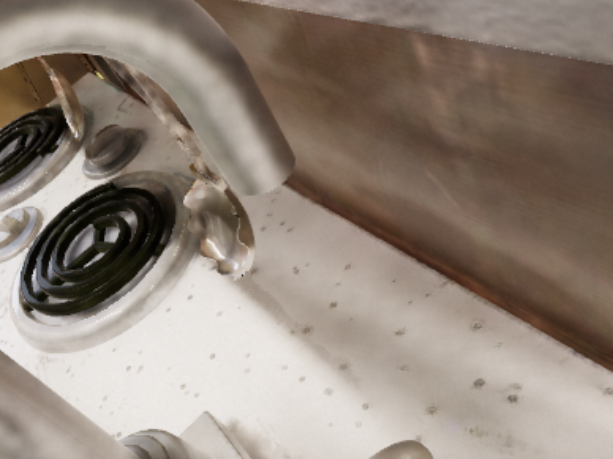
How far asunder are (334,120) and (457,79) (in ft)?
0.266

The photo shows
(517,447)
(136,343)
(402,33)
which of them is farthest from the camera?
(136,343)

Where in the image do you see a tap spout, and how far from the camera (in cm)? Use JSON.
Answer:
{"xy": [18, 8], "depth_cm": 8.6}

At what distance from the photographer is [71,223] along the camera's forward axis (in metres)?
0.357

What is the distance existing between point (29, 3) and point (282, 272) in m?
0.207

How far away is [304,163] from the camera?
0.298 meters

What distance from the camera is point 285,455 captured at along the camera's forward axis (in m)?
0.221

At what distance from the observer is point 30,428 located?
114mm

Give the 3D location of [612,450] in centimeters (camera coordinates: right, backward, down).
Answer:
(9.3, -18.6, 6.7)

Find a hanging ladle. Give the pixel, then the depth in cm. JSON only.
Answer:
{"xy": [217, 237], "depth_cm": 21.1}

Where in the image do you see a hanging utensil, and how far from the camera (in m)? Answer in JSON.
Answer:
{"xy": [70, 98], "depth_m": 0.309}

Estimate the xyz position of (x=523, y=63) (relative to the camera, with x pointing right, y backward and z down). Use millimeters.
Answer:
(51, -138, -39)

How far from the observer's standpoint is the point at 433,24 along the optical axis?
0.103 metres

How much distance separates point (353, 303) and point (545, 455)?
3.66 inches

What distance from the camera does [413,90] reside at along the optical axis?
17.9cm

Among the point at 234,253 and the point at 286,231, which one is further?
the point at 286,231

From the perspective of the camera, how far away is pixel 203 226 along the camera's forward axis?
0.693ft

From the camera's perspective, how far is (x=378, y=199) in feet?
0.853

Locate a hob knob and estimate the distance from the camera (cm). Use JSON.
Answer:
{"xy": [2, 232], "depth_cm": 38.9}

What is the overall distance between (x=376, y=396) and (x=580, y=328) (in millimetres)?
76

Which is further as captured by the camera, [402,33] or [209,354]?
[209,354]
